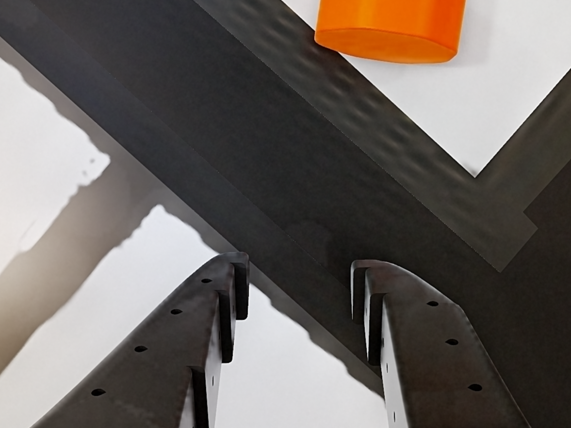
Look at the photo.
> Looking at this photo, what's the depth of the spot at pixel column 252, row 345? Use a full sentence.
The spot at pixel column 252, row 345 lies at roughly 17.4cm from the camera.
> Can you tell how far the spot at pixel column 436, row 113 is from the camera? Use a full sentence.
The distance between the camera and the spot at pixel column 436, row 113 comes out to 17.2cm.
> Of the two, the spot at pixel column 373, row 84 and the spot at pixel column 384, row 301, which one is farther back? Use a full sentence.
From the camera's viewpoint, the farther of the spot at pixel column 373, row 84 and the spot at pixel column 384, row 301 is the spot at pixel column 373, row 84.
> What's the range from the camera to the spot at pixel column 60, row 157? Use a full sentence.
The depth of the spot at pixel column 60, row 157 is 17.3cm.
